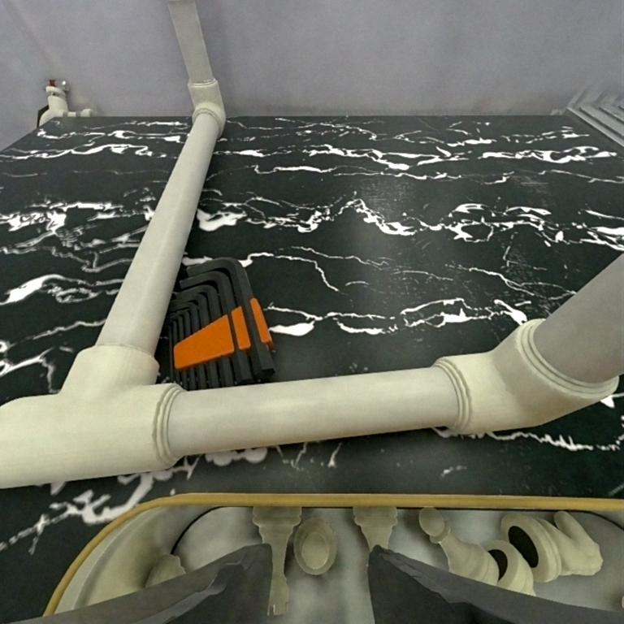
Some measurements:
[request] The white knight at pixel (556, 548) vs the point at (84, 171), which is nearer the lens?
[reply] the white knight at pixel (556, 548)
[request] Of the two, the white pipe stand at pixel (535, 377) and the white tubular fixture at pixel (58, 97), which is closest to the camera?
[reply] the white pipe stand
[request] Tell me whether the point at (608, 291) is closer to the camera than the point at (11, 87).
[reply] yes
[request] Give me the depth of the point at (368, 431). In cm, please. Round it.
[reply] 11 cm
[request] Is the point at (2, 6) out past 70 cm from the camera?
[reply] no
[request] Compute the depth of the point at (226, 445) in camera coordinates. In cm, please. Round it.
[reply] 11 cm
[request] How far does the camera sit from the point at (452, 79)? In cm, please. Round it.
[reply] 36 cm
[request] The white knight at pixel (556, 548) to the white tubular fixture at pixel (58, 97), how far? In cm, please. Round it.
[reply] 66 cm
